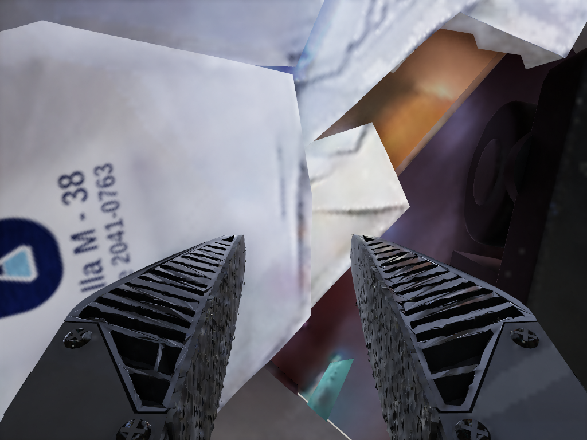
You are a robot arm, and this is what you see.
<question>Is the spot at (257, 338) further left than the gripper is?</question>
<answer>Yes</answer>
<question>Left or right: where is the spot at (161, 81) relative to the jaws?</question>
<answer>The answer is left.</answer>
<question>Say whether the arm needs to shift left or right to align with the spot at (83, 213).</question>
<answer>Left!</answer>
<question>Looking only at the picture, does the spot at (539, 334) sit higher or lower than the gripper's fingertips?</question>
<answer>In the picture, the spot at (539, 334) appears lower than the gripper's fingertips.</answer>
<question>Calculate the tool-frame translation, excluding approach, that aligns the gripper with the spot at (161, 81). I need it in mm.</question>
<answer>Move 48mm to the left and 40mm up.</answer>
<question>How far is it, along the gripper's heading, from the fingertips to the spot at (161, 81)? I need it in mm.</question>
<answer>Roughly 45mm ahead of the tips.</answer>
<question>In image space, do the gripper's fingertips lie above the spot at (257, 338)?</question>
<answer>Yes.</answer>
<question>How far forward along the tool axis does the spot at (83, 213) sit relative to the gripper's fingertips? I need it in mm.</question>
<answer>Estimated 31mm.</answer>
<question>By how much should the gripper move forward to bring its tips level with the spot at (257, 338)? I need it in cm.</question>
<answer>1.5cm or so.</answer>
